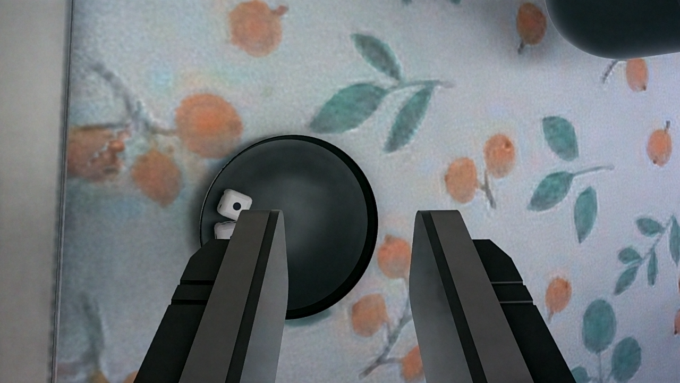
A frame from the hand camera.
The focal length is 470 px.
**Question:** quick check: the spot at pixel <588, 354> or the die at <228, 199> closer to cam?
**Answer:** the die at <228, 199>

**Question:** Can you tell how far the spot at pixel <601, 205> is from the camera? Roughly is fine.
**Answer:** approximately 31cm

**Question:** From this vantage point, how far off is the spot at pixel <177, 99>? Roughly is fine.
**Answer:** approximately 20cm

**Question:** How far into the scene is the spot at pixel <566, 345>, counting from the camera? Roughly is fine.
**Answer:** approximately 31cm

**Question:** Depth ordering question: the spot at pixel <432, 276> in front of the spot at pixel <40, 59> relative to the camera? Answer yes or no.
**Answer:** yes

